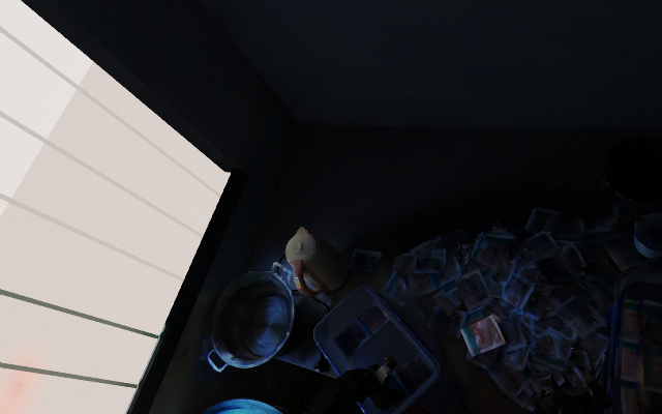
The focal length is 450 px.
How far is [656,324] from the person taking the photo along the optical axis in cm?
109.4

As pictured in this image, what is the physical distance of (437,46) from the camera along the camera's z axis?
1.348 meters

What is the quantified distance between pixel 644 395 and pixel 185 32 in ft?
5.220

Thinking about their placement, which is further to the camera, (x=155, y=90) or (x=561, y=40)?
(x=155, y=90)

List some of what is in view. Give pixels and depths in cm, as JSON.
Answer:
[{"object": "clear plastic container", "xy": [393, 342], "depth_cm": 142.8}, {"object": "packet", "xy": [371, 260], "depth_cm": 158.2}, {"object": "steel stockpot", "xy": [269, 319], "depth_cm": 164.8}, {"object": "cream container", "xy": [306, 248], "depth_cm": 143.4}]

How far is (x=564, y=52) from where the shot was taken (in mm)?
1229

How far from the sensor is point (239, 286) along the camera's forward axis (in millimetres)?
1619

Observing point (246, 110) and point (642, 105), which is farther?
point (246, 110)

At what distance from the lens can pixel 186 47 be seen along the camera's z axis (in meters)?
1.442

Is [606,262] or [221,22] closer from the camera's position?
[606,262]

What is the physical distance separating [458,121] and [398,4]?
553mm

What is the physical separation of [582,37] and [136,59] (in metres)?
1.214

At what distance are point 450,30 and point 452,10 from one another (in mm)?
71

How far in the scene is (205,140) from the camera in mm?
1562

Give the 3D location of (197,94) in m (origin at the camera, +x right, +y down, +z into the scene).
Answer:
(-0.444, -0.372, 1.498)

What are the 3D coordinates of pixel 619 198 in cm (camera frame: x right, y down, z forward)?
(77.9, -2.4, 122.3)

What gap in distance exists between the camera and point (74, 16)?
1130 millimetres

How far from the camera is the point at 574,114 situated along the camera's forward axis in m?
1.439
